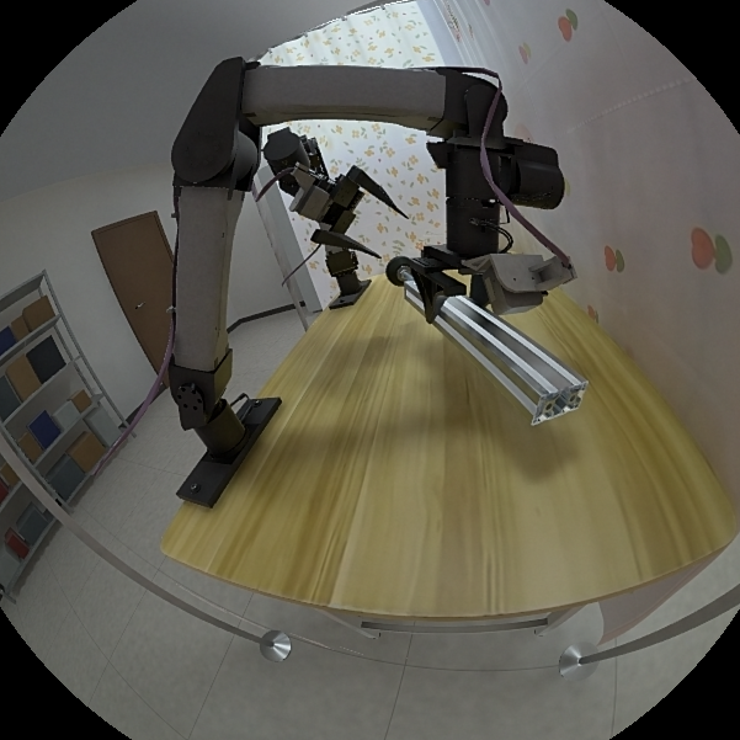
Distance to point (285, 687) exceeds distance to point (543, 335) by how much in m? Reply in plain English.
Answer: 0.105 metres behind.
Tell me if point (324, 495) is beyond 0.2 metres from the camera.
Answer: yes
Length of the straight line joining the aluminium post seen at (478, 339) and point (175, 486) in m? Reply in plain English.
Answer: I'd say 1.925 metres.
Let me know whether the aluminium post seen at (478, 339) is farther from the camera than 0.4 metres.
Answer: no
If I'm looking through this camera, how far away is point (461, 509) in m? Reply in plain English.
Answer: Roughly 0.233 metres from the viewpoint.
